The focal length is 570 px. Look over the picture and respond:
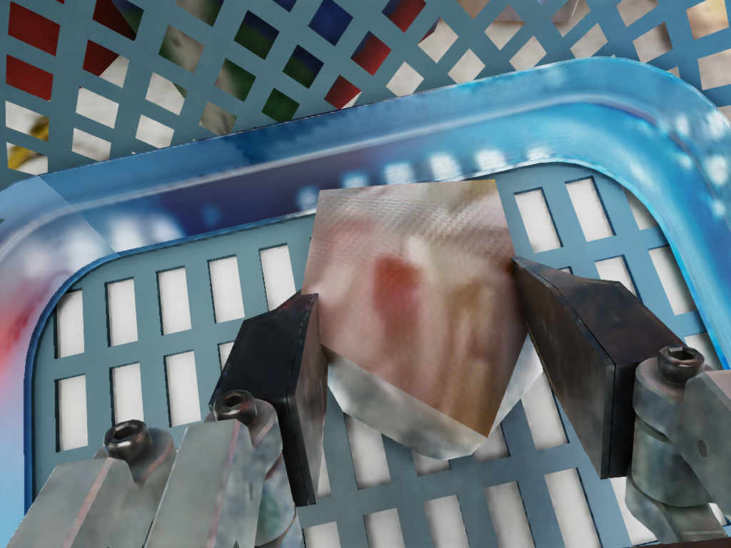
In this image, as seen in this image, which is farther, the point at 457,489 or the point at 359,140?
the point at 359,140

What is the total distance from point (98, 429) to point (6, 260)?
0.203 ft

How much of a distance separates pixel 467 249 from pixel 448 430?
4.1 cm

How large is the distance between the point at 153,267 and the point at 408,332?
0.322ft

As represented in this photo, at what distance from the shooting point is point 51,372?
0.168 m

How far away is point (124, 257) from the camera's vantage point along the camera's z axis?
0.179 m

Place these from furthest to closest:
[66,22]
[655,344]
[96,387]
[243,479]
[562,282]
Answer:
[96,387] > [66,22] > [562,282] > [655,344] > [243,479]

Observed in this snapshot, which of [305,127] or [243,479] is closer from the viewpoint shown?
[243,479]

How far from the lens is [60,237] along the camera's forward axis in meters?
0.177

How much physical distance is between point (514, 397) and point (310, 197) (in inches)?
3.50

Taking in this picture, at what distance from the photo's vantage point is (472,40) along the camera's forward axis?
0.532 ft

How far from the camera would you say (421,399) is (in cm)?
10.9

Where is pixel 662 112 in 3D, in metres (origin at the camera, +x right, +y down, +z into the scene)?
(0.091, -0.050, 0.175)

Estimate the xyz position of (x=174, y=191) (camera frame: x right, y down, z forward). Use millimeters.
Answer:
(-61, -26, 180)

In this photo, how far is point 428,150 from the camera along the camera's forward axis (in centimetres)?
17.9

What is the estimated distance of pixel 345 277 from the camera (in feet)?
0.396

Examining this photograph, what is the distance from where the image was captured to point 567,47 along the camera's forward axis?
6.70 inches

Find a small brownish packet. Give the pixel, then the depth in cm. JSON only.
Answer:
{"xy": [394, 357], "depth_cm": 11.2}
